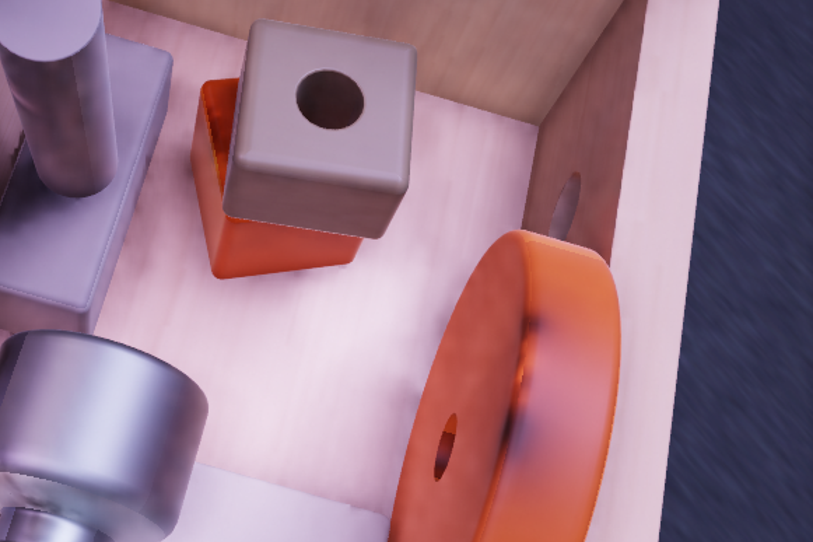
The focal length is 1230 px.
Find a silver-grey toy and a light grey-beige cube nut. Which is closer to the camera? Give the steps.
Silver-grey toy: pixel (51, 401), depth ≈ 17.9 cm
Light grey-beige cube nut: pixel (349, 128), depth ≈ 20.0 cm
Depths: 17.9 < 20.0
Answer: silver-grey toy
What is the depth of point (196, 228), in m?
0.243
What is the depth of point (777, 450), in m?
0.256
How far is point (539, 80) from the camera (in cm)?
24.9
